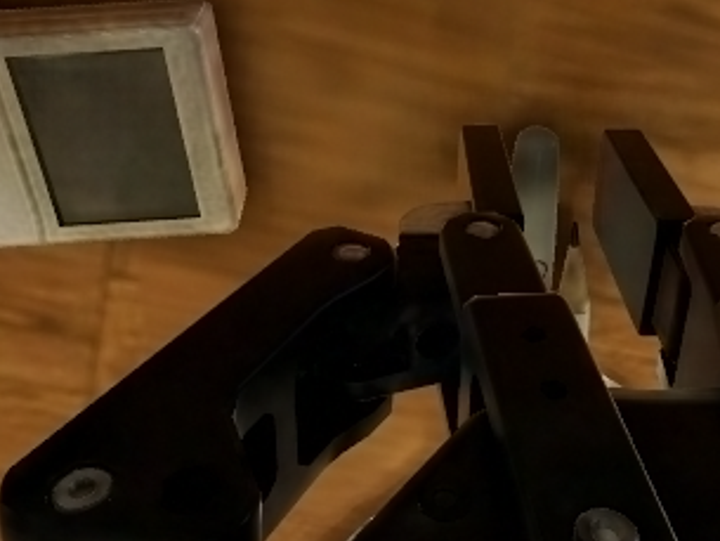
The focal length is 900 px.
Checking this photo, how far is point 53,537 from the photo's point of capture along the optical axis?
0.082 meters

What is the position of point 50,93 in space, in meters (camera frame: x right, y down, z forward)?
(-0.053, -0.031, 0.156)

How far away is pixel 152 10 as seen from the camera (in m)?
0.155

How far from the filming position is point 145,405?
3.76 inches

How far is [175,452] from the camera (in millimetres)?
90

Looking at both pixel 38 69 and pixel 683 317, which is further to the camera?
pixel 38 69

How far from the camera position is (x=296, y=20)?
0.534ft

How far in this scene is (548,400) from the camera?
88mm

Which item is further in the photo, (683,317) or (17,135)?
(17,135)

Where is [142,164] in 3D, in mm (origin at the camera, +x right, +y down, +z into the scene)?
(-39, -20, 165)

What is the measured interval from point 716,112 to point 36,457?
13.9 centimetres

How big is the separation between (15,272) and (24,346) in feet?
0.070

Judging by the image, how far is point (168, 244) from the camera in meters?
0.196

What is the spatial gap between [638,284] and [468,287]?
0.144ft

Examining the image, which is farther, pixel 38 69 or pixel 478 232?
pixel 38 69

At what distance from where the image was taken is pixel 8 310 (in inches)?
8.20

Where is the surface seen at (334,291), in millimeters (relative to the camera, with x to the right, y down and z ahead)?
(-3, 2, 112)

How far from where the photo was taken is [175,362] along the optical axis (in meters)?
0.101

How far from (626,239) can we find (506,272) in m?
0.043

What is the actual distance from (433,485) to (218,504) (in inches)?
0.79

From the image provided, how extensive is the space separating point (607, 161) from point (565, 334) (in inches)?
2.82
